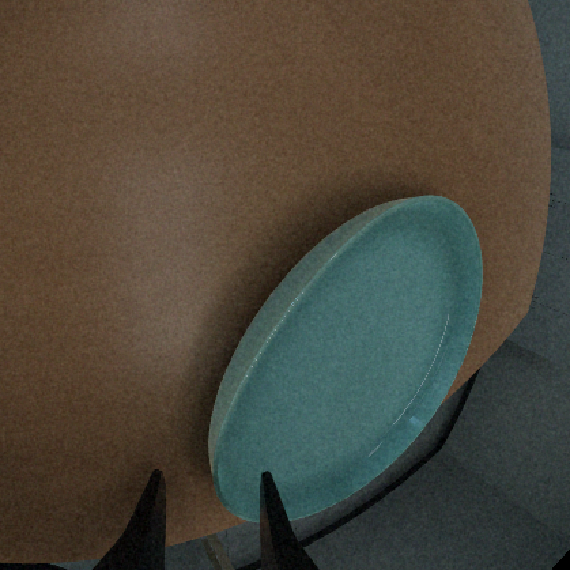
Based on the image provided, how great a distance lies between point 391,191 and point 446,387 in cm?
15.1

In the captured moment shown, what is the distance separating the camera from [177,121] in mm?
70

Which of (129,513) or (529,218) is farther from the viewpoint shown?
(529,218)

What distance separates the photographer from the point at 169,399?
0.10m

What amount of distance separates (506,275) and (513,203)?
0.08m

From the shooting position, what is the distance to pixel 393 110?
0.11 m

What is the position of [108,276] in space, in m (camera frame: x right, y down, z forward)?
(-0.047, -0.002, 0.072)

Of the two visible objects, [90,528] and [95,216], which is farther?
[90,528]

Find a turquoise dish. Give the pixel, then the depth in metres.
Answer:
(302, 367), 0.121 metres

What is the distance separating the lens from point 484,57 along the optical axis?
6.16 inches

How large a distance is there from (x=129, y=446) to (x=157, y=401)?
0.97 inches

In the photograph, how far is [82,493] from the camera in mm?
88

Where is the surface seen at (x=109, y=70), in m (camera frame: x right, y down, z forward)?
(-0.042, -0.055, 0.054)

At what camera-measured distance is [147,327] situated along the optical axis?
0.08 metres

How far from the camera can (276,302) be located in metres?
0.09

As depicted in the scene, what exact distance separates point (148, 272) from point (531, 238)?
1.503 feet

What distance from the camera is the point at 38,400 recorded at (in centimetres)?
6.9

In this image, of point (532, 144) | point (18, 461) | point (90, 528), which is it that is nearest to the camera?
point (18, 461)
